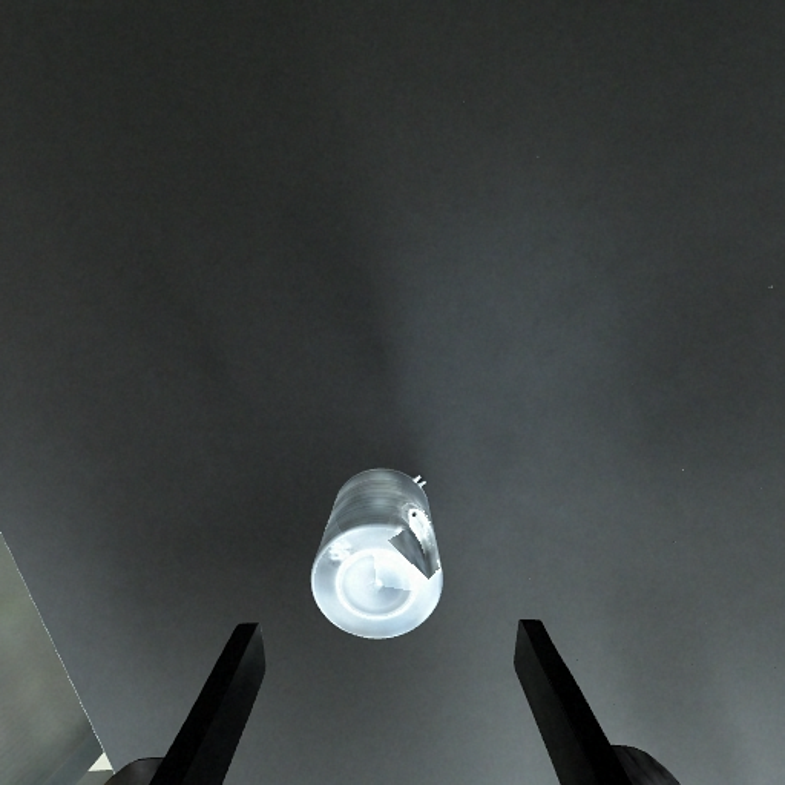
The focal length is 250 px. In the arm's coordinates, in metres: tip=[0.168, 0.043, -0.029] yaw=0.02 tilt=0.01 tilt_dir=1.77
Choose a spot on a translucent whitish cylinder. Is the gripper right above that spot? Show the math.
Translucent whitish cylinder: pixel (393, 594)
Where the gripper would land: (391, 581)
Gap right in the image ≈ 0.001 m
Gap up in the image ≈ -0.006 m
Image right, in the arm's axes = (cos(yaw), sin(yaw)) = (cos(0.02), sin(0.02)) = (1.000, 0.020)
Image up, in the arm's axes = (-sin(yaw), cos(yaw)) = (-0.020, 1.000)
Move = gap right · image right + gap up · image up = 0.001 · (1.000, 0.020) + (-0.006) · (-0.020, 1.000) = (0.001, -0.006) m
New position = tip + move = (0.168, 0.043) + (0.001, -0.006) = (0.169, 0.037) m
Length of the move = √(0.001² + (-0.006)²) = 0.006 m
Lined up (within 0.02 m)? 0.006 < 0.02, so yes
